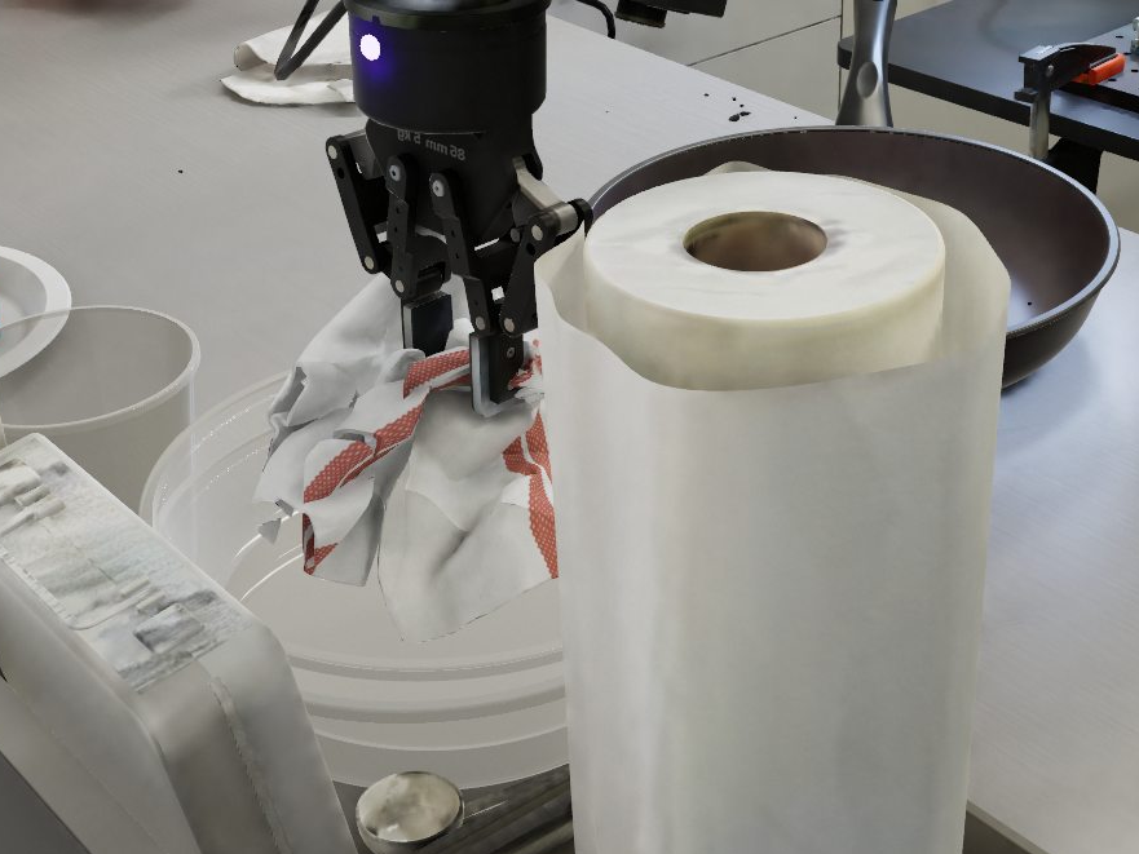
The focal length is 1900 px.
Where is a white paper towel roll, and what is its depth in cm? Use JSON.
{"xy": [835, 602], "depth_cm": 52.3}
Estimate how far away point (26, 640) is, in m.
0.732
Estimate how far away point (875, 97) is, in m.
1.262
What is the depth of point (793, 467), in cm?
49.6
